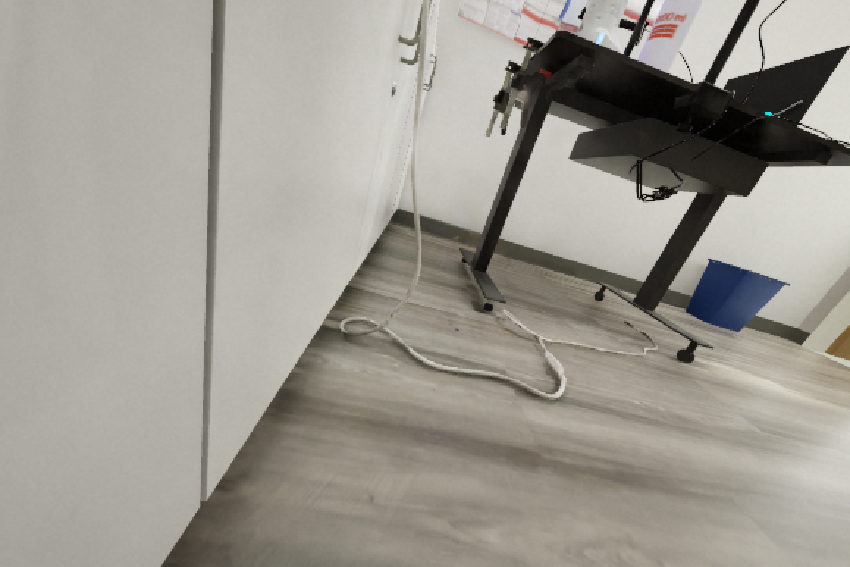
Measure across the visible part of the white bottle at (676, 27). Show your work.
Physical span ≈ 9.2 cm
Endpoints: (656, 17), (688, 33)
Span in the image = sqrt((688 - 656)^2 + (33 - 17)^2) = 36 px
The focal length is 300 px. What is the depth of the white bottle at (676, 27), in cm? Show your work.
Distance = focal length * physical span / span in the image = 300 * 9.2 / 36 = 76.7 cm
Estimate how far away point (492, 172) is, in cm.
181.1
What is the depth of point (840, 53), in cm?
79.8
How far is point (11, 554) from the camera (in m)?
0.085
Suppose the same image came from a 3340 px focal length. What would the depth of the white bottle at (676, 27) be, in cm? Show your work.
Distance = focal length * physical span / span in the image = 3340 * 9.2 / 36 = 853.6 cm
